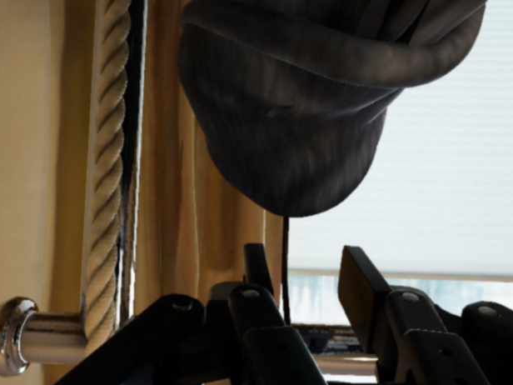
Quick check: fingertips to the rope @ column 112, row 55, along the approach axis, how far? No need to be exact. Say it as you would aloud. four centimetres
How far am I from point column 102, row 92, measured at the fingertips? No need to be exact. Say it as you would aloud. ten centimetres
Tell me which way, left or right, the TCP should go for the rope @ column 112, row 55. left
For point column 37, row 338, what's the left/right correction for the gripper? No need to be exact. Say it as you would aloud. left by eleven centimetres
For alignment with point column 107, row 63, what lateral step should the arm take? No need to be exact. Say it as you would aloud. left by eight centimetres
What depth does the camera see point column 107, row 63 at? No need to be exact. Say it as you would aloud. eighteen centimetres
